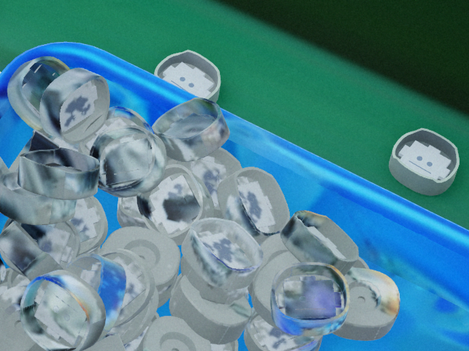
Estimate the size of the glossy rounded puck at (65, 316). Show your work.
Physical span ~ 3.2 cm
Opposite edges: (27, 284), (96, 341)
Span in the image = sqrt((96 - 27)**2 + (341 - 284)**2) = 89 px
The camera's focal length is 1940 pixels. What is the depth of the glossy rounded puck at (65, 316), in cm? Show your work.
Distance from the camera = focal length * physical span / span in the image = 1940 * 3.2 / 89 = 69.8 cm
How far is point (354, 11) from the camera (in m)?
0.900
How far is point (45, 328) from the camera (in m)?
0.711
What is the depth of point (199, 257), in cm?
74.5
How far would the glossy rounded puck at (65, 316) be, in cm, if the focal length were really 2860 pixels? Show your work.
Distance from the camera = focal length * physical span / span in the image = 2860 * 3.2 / 89 = 102.8 cm
